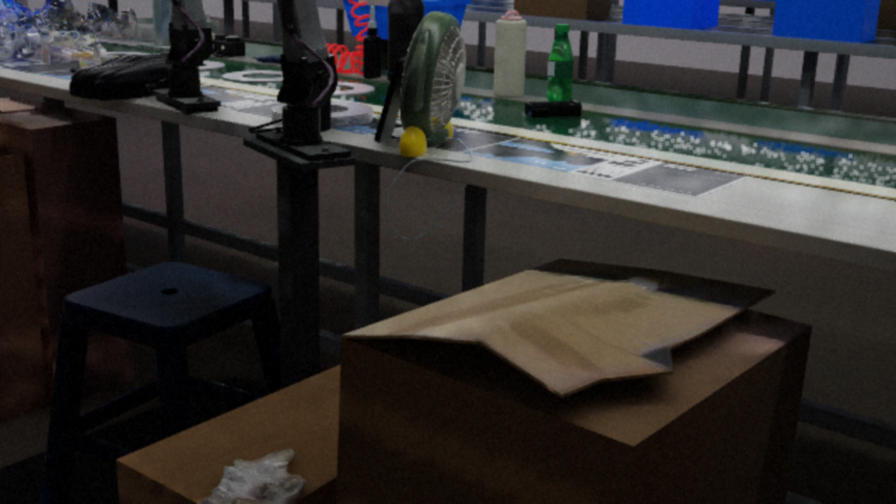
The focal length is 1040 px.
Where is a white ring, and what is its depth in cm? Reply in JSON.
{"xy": [356, 111], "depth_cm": 203.7}
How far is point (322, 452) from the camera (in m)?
1.474
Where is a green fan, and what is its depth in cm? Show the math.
Pixel: (427, 95)
Edge pixels: (426, 150), (440, 11)
Apparent span = sqrt((440 - 426)^2 + (150 - 11)^2) = 140 px
Real span ≈ 23.6 cm
Distance from the camera = focal length * real span / apparent span = 1040 * 23.6 / 140 = 175.3 cm
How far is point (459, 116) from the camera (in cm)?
215.0
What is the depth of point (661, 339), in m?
1.275
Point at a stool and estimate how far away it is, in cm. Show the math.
Pixel: (193, 308)
Edge pixels: (50, 408), (272, 289)
Apparent span = sqrt((272 - 50)^2 + (408 - 289)^2) = 252 px
Real span ≈ 46.5 cm
Distance from the camera = focal length * real span / apparent span = 1040 * 46.5 / 252 = 191.9 cm
